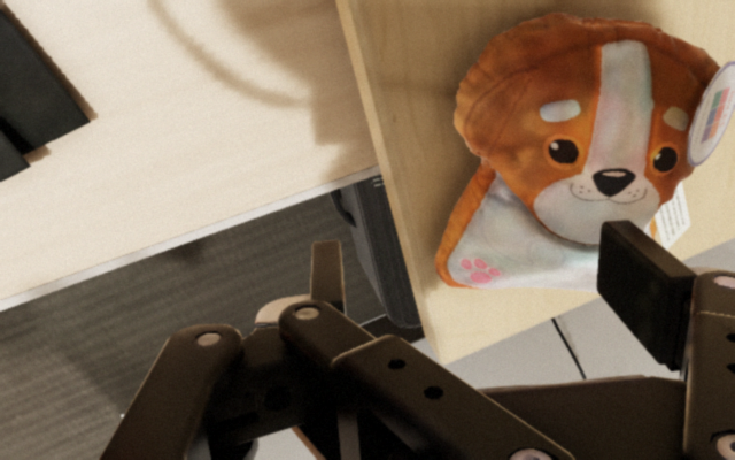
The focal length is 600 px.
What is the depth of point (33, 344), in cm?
114.7
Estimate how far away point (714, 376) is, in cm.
8.5
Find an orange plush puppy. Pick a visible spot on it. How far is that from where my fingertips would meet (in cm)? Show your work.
Where the fingertips would meet: at (465, 255), depth ~ 17.2 cm
Orange plush puppy: at (523, 221), depth ~ 23.6 cm
Ahead = object depth - fingertip depth = 23.6 - 17.2 = 6.4 cm
Right of the fingertips ~ 3.3 cm
Down from the fingertips ~ -1.1 cm
Straight-line distance = sqrt(ahead**2 + right**2 + down**2) = sqrt(6.4**2 + 3.3**2 + (-1.1)**2) = 7.3 cm
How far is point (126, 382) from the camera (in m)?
1.271
